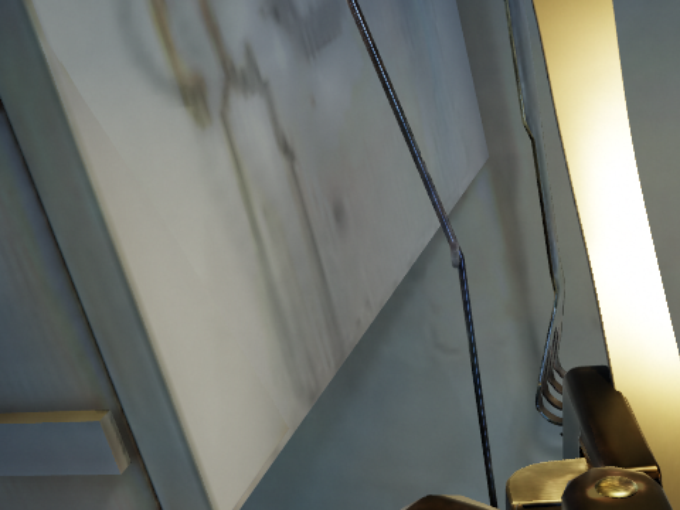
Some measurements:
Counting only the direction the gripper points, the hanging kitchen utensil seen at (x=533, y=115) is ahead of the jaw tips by 31.3 cm.
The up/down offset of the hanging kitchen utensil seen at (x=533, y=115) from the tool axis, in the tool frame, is 0.3 cm up.
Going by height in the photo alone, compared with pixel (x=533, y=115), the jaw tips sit lower.
